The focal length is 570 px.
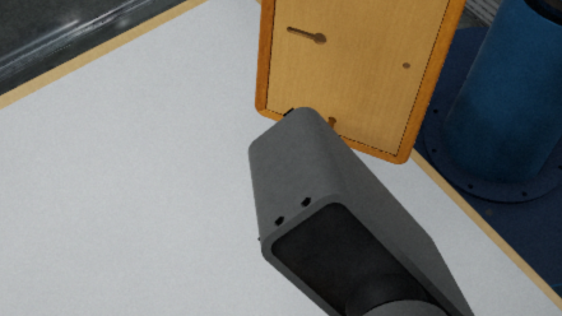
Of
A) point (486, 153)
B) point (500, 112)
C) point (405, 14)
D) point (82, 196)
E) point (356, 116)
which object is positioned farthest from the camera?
point (486, 153)

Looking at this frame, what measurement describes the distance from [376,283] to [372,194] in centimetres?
4.7

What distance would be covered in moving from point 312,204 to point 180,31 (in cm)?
61.1

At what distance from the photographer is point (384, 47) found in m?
0.35

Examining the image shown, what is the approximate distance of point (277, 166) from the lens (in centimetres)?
27.5

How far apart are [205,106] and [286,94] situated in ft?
1.08

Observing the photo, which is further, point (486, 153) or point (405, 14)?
point (486, 153)

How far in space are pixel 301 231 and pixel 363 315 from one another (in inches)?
1.70

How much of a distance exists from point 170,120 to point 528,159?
580 mm

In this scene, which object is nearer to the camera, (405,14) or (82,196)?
(405,14)

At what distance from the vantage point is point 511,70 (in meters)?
0.79

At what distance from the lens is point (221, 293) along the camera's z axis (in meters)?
0.61

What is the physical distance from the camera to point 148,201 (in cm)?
66.1

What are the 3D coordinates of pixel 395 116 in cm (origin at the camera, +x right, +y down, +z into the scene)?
(7.7, -2.8, 38.7)

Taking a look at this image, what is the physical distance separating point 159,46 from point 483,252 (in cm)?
48.7

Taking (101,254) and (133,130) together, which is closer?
(101,254)

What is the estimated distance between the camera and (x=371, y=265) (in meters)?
0.26

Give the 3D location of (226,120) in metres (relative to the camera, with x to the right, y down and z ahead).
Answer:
(-0.070, -0.048, 0.715)

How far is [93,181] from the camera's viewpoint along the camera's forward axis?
0.68m

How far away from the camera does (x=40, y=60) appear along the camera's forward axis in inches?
58.66

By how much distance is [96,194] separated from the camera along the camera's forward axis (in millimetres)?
667

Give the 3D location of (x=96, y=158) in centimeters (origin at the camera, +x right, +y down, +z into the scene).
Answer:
(-23.0, 0.1, 69.1)

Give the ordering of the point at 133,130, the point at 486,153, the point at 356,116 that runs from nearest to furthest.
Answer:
the point at 356,116
the point at 133,130
the point at 486,153
